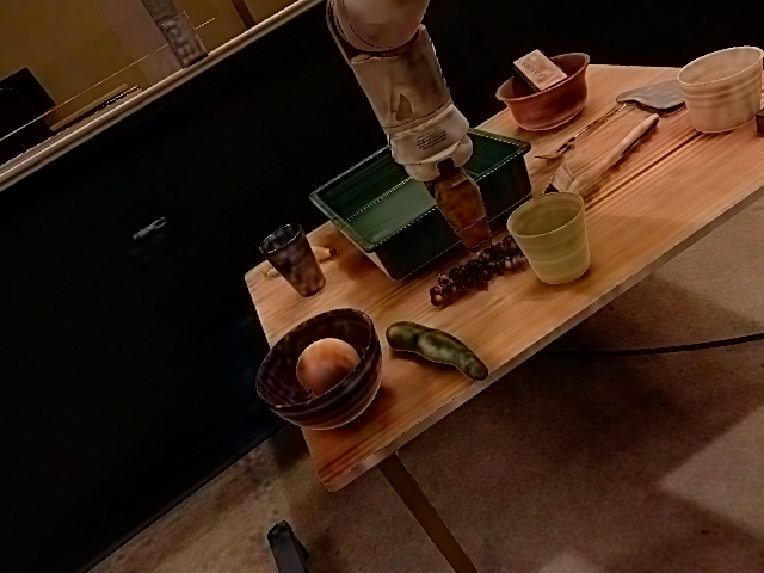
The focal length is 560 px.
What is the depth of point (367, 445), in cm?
56.6
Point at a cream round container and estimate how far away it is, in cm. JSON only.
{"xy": [718, 98], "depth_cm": 68.5}
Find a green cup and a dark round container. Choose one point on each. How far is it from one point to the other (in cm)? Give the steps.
Green cup: pixel (549, 247), depth ≈ 58.8 cm
Dark round container: pixel (285, 386), depth ≈ 64.4 cm
Gap across the image ≈ 32.7 cm
Depth gap = 64.4 − 58.8 = 5.6 cm
Distance = √(gap across the image² + depth gap²) = √(32.7² + 5.6²) = 33.2 cm
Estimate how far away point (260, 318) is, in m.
0.89
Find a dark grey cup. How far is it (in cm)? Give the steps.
Position in the image: (296, 251)
Edge pixels: (273, 231), (324, 286)
Apparent size = √((324 − 273)² + (286 − 231)²) = 75 px
Physical size ≈ 11.6 cm
Distance = focal length × physical size / apparent size = 560 × 11.6 / 75 = 86.6 cm
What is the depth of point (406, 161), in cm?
59.0
